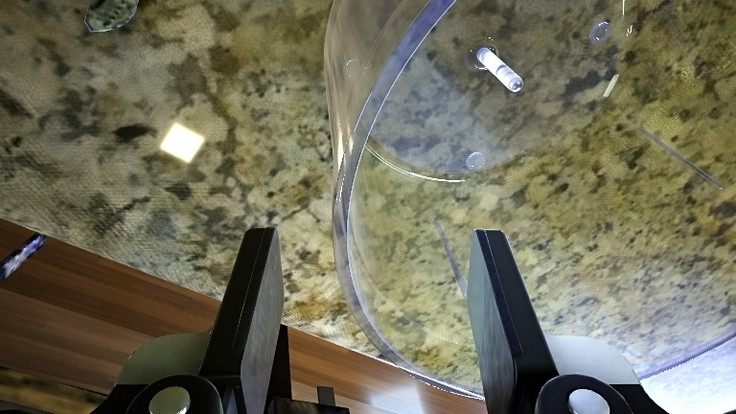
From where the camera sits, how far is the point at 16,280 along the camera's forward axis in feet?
4.265

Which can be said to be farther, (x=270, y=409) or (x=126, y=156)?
(x=270, y=409)

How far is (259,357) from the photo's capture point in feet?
0.288

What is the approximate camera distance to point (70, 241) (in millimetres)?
213

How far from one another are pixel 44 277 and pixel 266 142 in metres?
1.372

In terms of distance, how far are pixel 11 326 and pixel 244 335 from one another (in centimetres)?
163.2

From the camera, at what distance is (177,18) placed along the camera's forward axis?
171mm

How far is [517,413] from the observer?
0.079 meters

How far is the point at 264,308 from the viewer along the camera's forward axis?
0.301ft

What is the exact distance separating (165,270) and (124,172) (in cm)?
5.2

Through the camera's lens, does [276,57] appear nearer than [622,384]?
No

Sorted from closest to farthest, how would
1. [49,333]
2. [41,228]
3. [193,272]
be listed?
1. [41,228]
2. [193,272]
3. [49,333]

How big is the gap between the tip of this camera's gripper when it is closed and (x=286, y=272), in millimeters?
138

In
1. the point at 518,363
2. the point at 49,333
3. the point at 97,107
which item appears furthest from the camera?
the point at 49,333

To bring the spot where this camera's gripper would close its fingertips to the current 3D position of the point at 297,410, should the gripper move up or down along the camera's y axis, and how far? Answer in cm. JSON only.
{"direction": "down", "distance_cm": 18.1}

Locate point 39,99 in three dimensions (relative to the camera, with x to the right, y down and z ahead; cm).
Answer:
(-11.3, -3.7, 17.8)

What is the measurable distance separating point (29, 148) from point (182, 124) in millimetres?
55

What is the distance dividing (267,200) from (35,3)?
4.08 inches

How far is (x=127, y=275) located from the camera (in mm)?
1352

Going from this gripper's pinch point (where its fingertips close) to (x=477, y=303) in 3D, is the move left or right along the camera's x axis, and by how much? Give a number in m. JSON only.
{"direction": "right", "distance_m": 0.020}

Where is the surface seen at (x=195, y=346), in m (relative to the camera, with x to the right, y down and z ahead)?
(-0.027, 0.022, 0.081)

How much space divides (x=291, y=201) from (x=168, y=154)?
53 mm

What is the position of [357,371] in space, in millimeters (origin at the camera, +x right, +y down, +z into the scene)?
(-34, 559, 1752)

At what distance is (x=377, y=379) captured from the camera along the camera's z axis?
1798 mm

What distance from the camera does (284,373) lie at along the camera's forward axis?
0.694 meters

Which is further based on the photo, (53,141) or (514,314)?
(53,141)

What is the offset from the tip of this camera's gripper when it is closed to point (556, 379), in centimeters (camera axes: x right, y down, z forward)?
(2.4, 1.1, -4.2)
